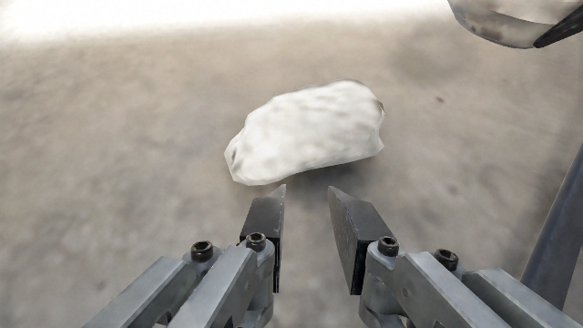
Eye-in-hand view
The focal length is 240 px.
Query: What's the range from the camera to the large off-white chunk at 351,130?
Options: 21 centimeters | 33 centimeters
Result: 21 centimeters
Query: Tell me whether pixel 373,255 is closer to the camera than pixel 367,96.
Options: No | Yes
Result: Yes
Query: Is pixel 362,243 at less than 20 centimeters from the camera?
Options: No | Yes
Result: Yes
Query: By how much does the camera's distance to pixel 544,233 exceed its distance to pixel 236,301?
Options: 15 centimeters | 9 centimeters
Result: 15 centimeters
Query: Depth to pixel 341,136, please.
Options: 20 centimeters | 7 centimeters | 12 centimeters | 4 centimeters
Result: 20 centimeters
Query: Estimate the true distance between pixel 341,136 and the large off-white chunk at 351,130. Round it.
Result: 1 centimeter
